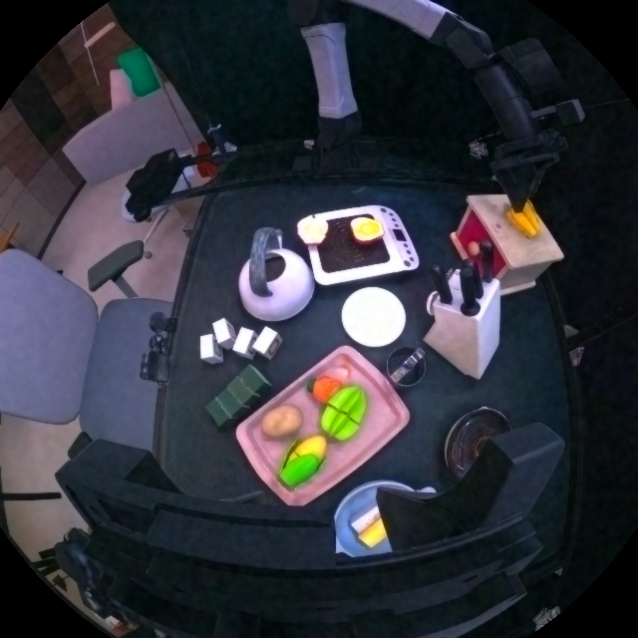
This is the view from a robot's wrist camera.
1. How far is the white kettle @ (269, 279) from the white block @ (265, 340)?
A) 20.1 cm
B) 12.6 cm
B)
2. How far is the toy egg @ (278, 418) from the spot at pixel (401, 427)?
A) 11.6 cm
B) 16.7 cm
B)
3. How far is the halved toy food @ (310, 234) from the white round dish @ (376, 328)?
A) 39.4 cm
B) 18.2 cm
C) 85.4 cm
B)
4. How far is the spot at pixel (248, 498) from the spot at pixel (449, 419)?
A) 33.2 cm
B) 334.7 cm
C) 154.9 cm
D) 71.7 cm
A)
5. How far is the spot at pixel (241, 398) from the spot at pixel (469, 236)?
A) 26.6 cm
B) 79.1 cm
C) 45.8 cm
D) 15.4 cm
C)
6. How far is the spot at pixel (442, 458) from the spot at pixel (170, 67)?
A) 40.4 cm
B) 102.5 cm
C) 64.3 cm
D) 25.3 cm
B)
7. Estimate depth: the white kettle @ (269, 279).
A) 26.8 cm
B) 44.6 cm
B)
